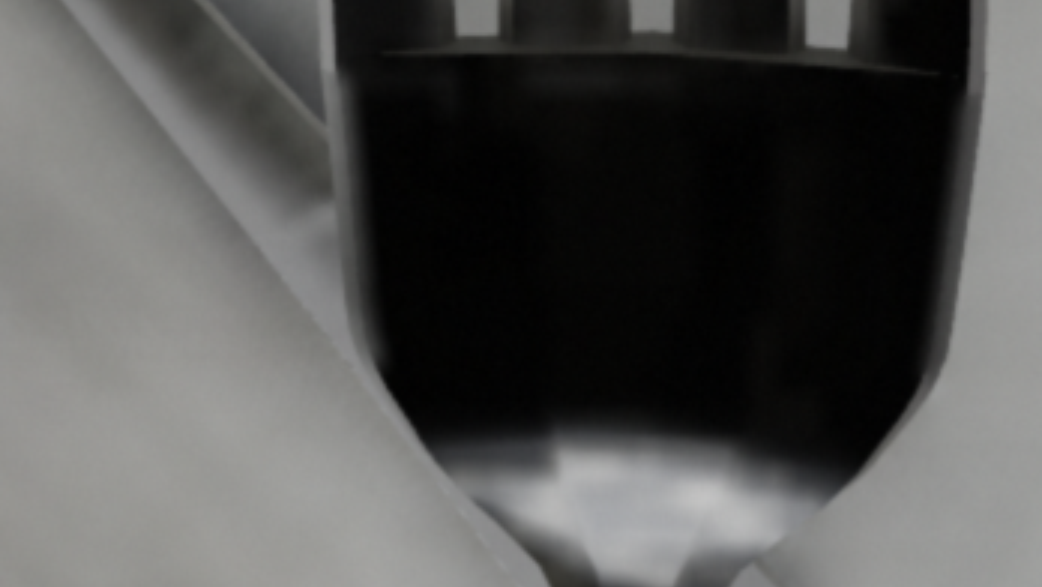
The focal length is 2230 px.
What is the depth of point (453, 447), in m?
0.112
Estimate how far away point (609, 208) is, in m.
0.108
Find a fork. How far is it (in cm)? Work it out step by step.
Location: (723, 238)
Endpoints: (339, 245), (963, 245)
Apparent span = 963 − 339 = 624 px
True span ≈ 3.0 cm
Distance from the camera = focal length × true span / apparent span = 2230 × 3.0 / 624 = 10.7 cm
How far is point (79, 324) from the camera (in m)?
0.195
